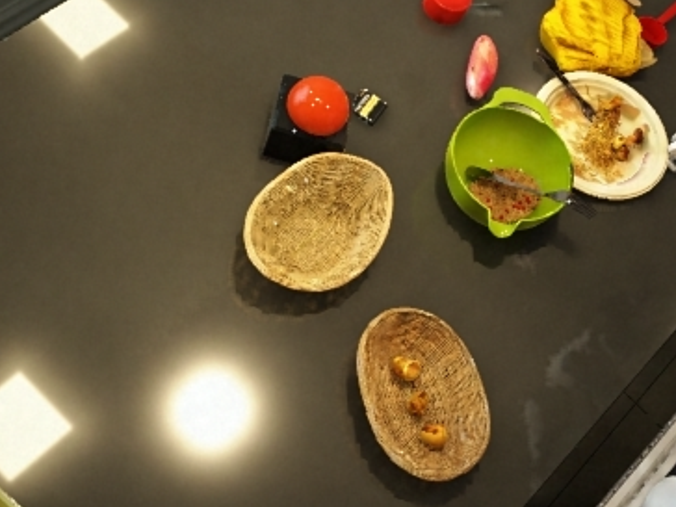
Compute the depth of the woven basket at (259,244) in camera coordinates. ~1.28 m
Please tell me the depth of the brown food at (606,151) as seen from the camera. ~1.54 m
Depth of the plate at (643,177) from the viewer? ~1.54 m
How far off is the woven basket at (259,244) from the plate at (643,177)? ~0.64 m
